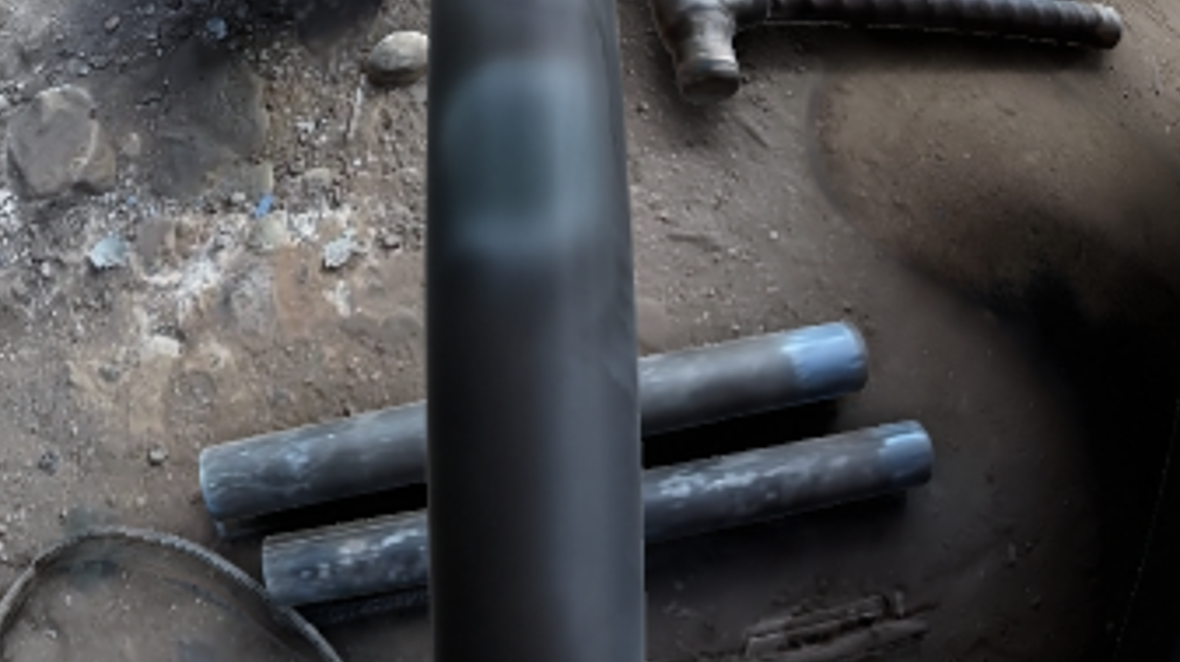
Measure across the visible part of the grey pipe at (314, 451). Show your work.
True size ≈ 3.0 cm
Endpoints: (308, 423), (325, 500)
Apparent size = sqrt((325 - 308)^2 + (500 - 423)^2) = 79 px
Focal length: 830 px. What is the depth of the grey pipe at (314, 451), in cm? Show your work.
Distance = focal length * true size / apparent size = 830 * 3.0 / 79 = 31.5 cm
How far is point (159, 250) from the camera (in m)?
0.34
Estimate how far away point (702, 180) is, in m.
0.35
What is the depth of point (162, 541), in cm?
31.0
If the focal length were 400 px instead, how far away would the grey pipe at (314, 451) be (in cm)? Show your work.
Distance = focal length * true size / apparent size = 400 * 3.0 / 79 = 15.2 cm
